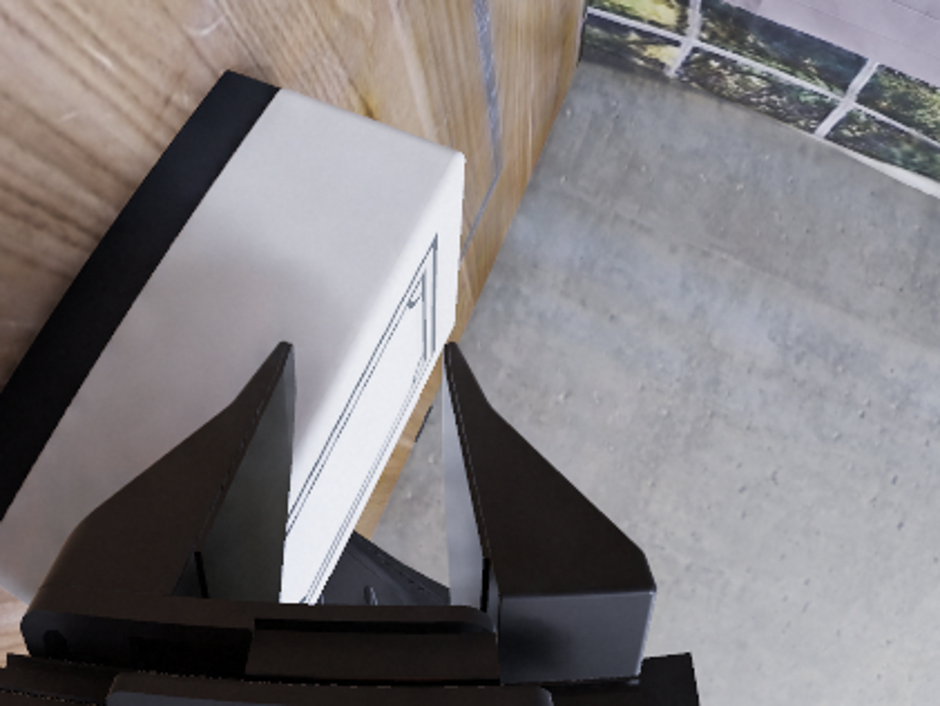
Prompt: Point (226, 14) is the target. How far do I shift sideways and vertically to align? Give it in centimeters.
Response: 4.7 centimetres to the left and 7.0 centimetres up

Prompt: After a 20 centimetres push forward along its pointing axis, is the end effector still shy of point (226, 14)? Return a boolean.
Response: false

